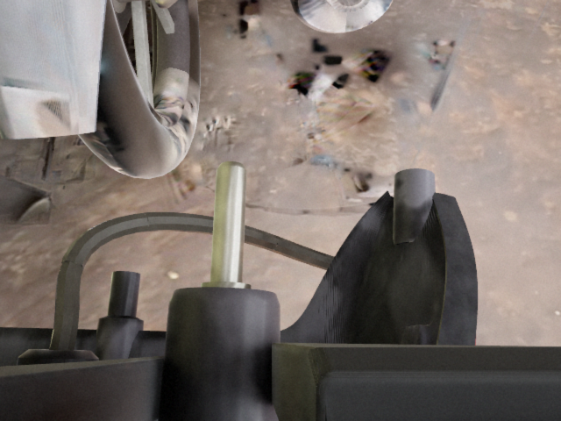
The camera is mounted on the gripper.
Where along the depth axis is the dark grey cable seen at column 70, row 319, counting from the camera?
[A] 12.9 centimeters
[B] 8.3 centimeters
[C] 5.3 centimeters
A
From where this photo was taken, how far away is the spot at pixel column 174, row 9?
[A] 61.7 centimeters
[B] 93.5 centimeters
B
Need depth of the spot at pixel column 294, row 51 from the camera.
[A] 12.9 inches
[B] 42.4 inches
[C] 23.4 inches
B
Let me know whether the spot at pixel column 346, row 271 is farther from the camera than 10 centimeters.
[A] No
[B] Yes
B
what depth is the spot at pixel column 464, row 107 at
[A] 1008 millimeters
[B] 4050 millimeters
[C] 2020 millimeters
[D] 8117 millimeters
A
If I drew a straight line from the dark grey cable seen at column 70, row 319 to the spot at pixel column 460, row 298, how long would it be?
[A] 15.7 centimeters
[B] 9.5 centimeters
B
